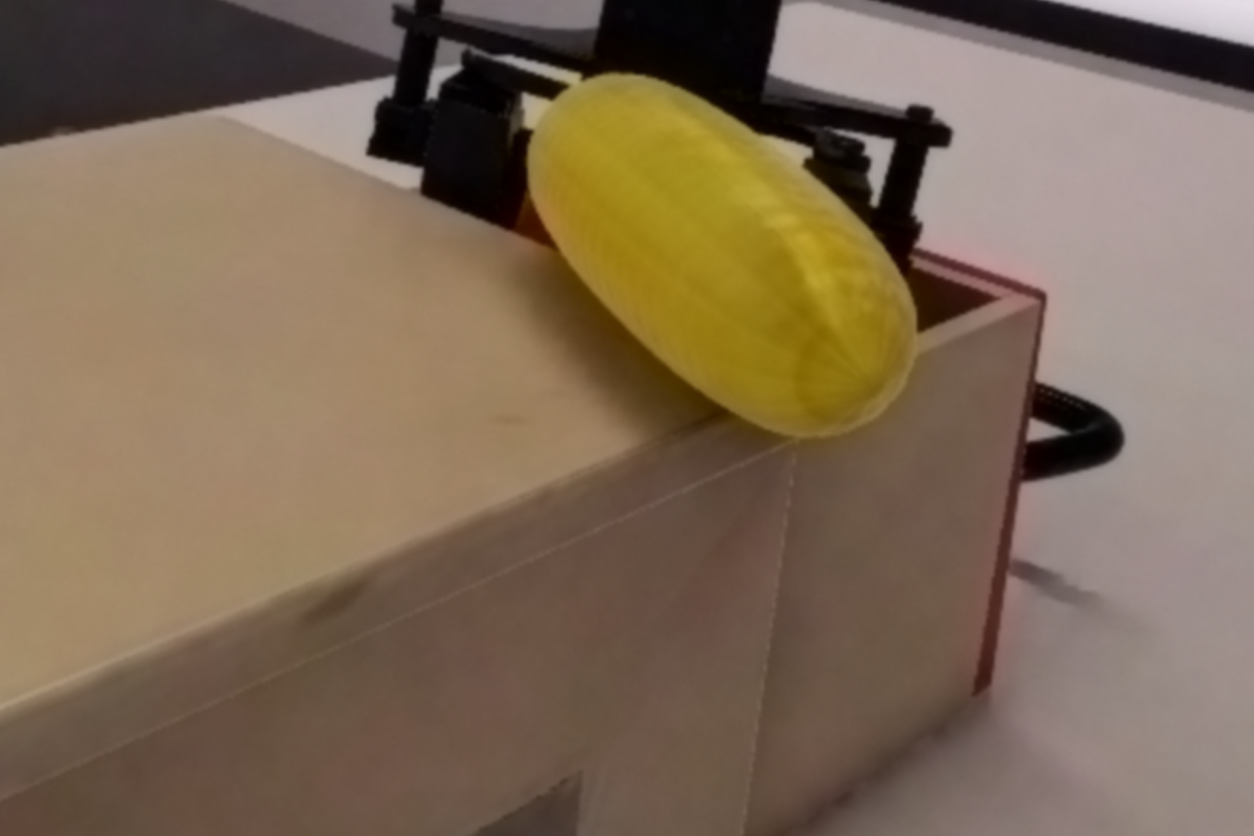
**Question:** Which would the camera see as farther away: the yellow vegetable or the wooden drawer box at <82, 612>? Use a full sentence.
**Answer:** Seen from the camera, of the yellow vegetable and the wooden drawer box at <82, 612> the further one is the yellow vegetable.

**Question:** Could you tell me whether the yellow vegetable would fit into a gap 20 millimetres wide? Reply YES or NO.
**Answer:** NO

